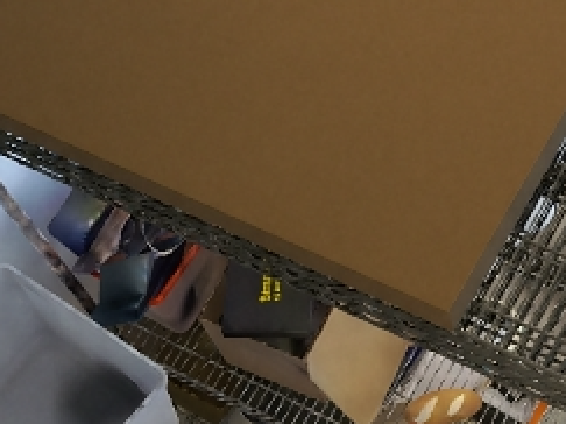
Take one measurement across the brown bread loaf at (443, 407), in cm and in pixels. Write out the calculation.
Physical size ≈ 13.6 cm
Opposite edges: (405, 407), (479, 407)
Size in pixels = 479 - 405 = 74 px
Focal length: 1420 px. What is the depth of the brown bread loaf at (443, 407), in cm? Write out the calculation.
Distance = focal length * physical size / size in pixels = 1420 * 13.6 / 74 = 261.0 cm
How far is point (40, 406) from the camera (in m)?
2.69
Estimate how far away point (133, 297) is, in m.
2.63
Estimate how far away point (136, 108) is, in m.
1.89
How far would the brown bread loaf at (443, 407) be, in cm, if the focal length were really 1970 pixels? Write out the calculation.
Distance = focal length * physical size / size in pixels = 1970 * 13.6 / 74 = 362.1 cm
